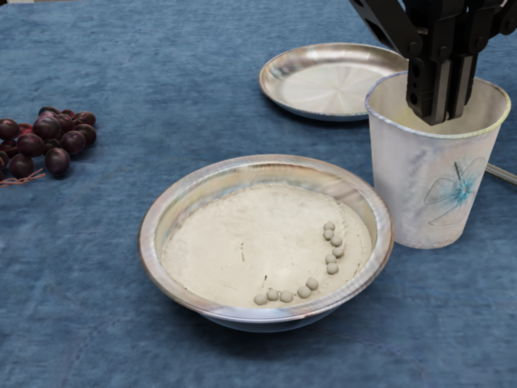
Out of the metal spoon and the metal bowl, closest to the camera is the metal bowl.
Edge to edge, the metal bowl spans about 13.2 cm.
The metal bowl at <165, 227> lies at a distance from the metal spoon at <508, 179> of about 22.9 cm.
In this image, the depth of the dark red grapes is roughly 46.0 cm.
